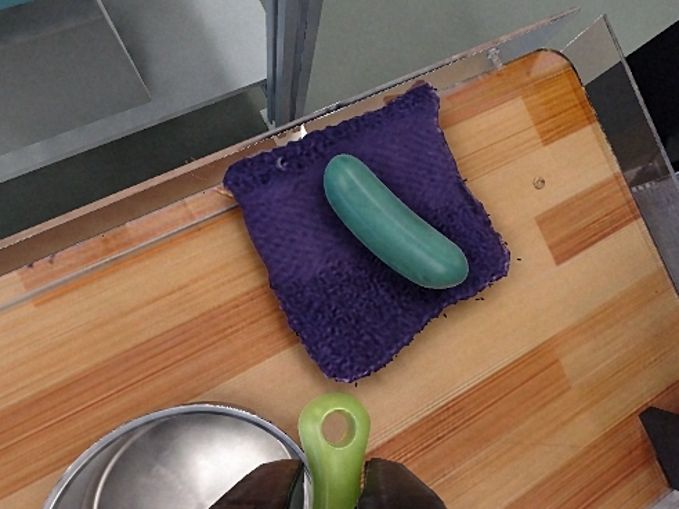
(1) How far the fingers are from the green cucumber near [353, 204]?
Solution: roughly 10.1 cm
